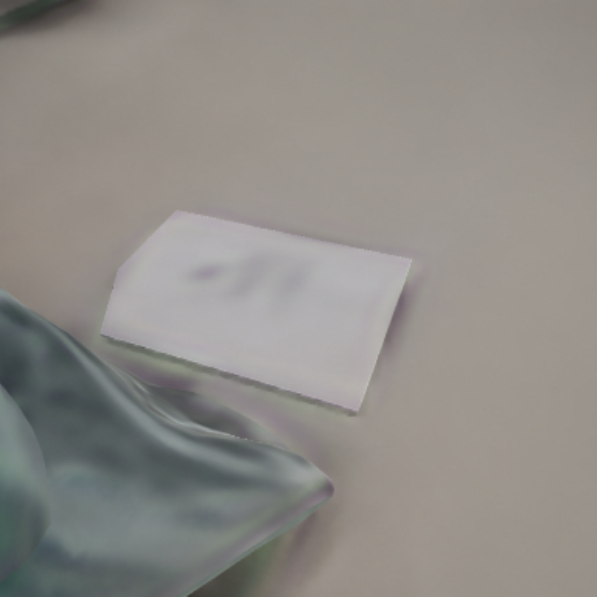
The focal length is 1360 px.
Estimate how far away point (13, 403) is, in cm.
23.3
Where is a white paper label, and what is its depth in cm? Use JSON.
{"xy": [257, 316], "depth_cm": 32.5}
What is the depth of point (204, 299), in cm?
32.8
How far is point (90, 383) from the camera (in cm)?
26.2
